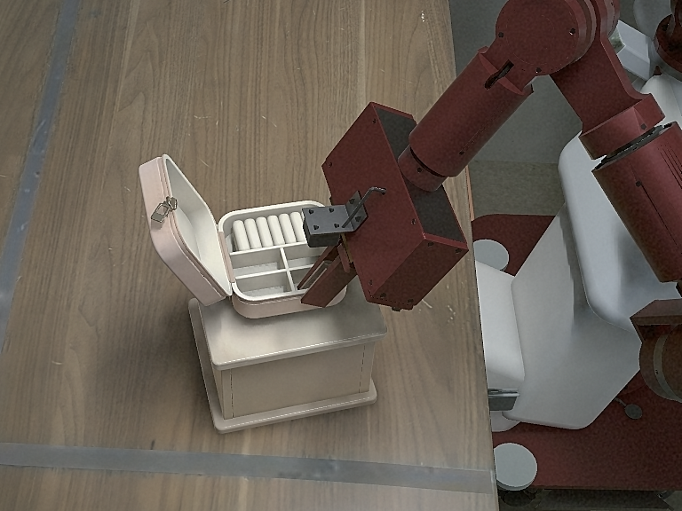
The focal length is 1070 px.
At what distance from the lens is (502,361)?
1.575 meters

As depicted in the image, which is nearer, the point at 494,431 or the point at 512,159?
the point at 494,431

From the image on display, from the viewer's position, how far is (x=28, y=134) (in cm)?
118.3

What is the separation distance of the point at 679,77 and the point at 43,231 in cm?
78.4

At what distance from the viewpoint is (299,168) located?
3.844ft

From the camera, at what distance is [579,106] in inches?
29.48

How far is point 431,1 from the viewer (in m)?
1.374

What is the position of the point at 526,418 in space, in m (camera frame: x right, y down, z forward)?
(0.286, 0.252, 1.661)

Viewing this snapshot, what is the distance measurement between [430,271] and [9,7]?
79.0 cm

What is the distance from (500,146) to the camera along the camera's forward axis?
7.856ft

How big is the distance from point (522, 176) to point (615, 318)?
1067 mm

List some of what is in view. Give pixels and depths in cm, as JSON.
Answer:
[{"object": "pink jewelry box", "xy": [206, 263], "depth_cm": 88.7}]

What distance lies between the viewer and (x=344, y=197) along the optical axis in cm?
83.1

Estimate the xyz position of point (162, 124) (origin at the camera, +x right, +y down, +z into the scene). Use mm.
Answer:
(-200, -147, 1204)

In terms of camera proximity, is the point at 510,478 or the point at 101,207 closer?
the point at 101,207

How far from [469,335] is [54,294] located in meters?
0.405

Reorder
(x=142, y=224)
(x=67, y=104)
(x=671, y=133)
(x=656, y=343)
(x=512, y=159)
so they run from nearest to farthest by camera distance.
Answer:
(x=671, y=133) → (x=656, y=343) → (x=142, y=224) → (x=67, y=104) → (x=512, y=159)

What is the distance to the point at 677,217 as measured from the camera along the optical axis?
28.34 inches
